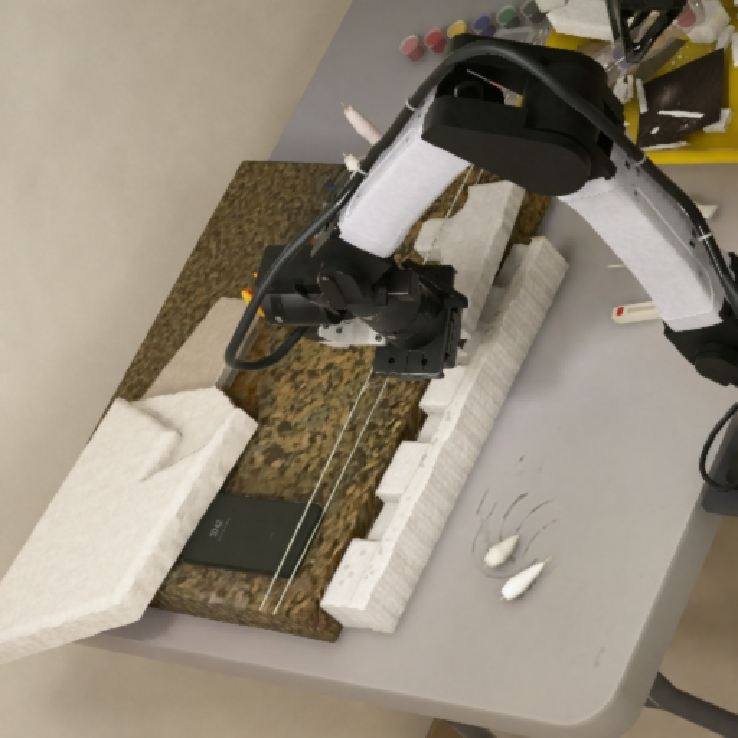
1. I want to know how far the white foam block near 104,536 is from the camera. Answer in feet. Reply in plain English.
Roughly 7.7 feet from the viewpoint.
2. The long white foam bar near 366,600 is less than 20 feet from camera, true? Return a boolean.
True
3. What is the depth value of the spot at pixel 317,655, in feet? Reply in plain English.
I'd estimate 7.3 feet.
4. How far is the black sandpaper sheet near 707,75 away from the long white foam bar near 366,600, in feet? Reply in plain English.
2.0 feet or so.
5. Could you estimate how far the spot at pixel 459,209 is from the camera, in feet? Reply in plain English.
Around 7.8 feet.
6. Distance of the black sandpaper sheet near 707,75 from the lens, in feet? Reply in plain English.
It's 7.7 feet away.
7. What's nearer the camera in this picture, the spot at pixel 208,153 or the black phone near 251,547? Reply in plain English.
The black phone near 251,547, by the look of it.
